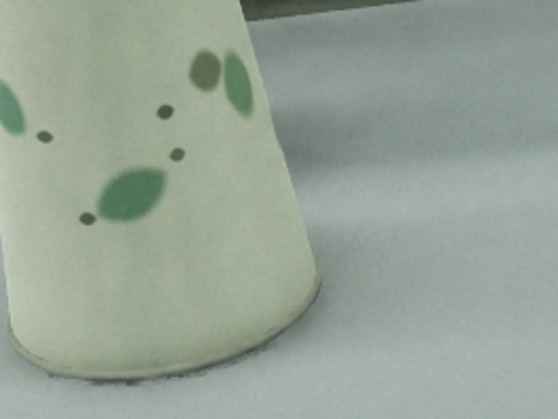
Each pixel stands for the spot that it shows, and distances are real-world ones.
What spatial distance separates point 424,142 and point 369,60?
0.077m

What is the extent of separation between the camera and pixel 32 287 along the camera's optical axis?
282mm

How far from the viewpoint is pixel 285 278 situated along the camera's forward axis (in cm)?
28.8

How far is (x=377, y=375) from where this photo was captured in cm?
26.7

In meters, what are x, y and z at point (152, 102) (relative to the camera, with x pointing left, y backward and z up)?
(0.025, -0.261, 0.021)

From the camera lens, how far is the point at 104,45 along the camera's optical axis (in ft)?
0.841

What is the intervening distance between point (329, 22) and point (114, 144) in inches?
9.26

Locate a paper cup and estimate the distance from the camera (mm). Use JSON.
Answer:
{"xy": [121, 70], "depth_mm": 258}

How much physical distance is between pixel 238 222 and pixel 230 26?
40 millimetres

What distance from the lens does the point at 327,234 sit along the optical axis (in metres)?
0.328

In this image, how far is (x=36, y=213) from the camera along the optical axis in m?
0.273

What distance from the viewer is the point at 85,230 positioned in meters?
0.269

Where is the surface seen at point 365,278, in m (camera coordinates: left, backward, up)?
(-0.020, -0.304, -0.016)

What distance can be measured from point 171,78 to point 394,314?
0.072 m

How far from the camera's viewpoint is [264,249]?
11.10 inches
